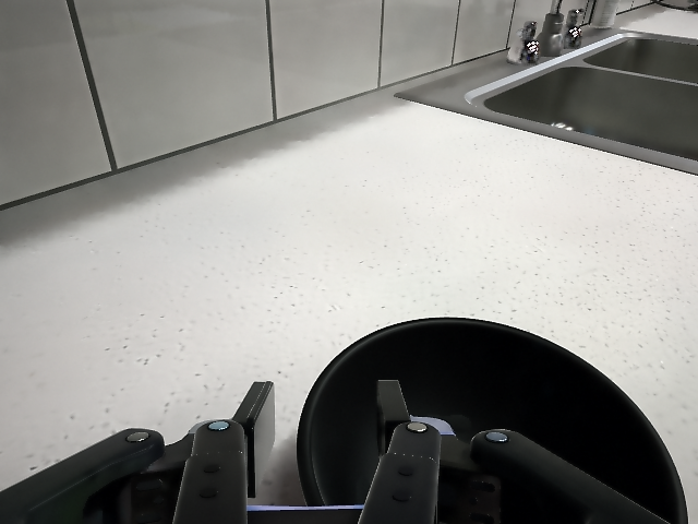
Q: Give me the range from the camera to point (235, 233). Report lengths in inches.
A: Estimated at 15.4 inches.
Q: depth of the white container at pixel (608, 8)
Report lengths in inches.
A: About 45.8 inches.
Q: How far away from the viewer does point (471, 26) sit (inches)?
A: The camera is 33.7 inches from point (471, 26).
